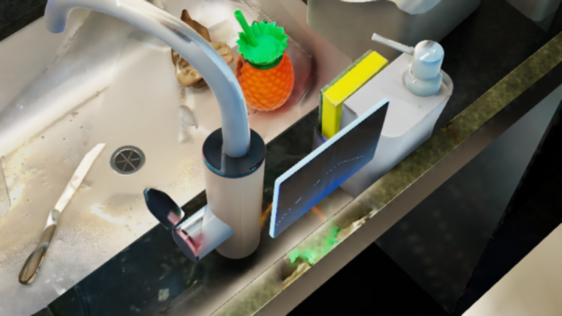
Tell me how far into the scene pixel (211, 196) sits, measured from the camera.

Approx. 886 millimetres.

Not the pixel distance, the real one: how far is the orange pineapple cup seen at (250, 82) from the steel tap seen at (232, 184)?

Approx. 370 millimetres.

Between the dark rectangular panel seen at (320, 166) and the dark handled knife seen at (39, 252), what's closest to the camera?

The dark rectangular panel.

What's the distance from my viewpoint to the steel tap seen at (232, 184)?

Approx. 844 millimetres.

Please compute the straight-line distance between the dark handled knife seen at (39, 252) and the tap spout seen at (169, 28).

Approx. 498 millimetres.

